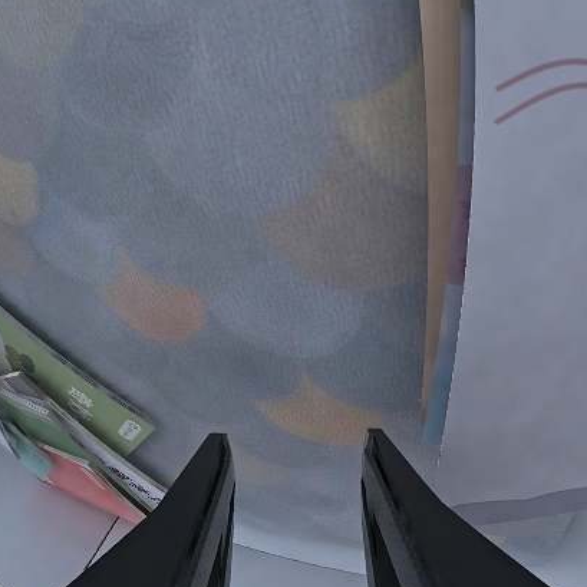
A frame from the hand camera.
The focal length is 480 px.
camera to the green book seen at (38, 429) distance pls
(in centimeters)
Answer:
37 centimeters.
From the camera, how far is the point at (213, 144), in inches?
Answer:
6 inches.
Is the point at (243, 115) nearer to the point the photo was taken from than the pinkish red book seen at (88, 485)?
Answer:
Yes.
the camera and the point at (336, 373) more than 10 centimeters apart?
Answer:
Yes.
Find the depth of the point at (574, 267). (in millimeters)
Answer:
85 millimeters.
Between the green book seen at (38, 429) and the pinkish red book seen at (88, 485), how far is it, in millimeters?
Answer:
84 millimeters.
